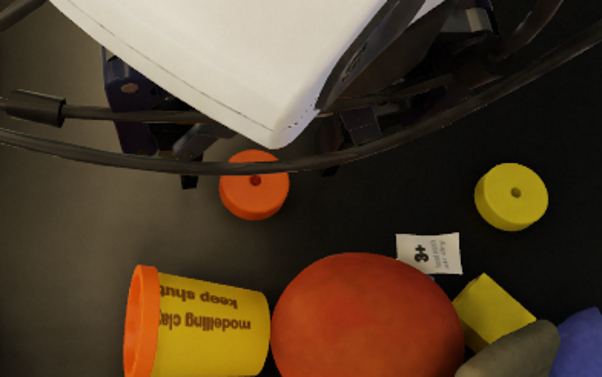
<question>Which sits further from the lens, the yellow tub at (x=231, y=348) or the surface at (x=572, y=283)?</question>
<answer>The surface at (x=572, y=283).</answer>
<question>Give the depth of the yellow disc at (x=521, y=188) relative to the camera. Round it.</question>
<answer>36 centimetres.</answer>
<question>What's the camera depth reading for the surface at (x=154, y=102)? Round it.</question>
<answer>22 centimetres.</answer>
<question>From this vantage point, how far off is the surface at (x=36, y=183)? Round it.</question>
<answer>31 centimetres.</answer>
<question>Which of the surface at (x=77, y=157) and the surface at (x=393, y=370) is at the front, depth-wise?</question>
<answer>The surface at (x=77, y=157).</answer>
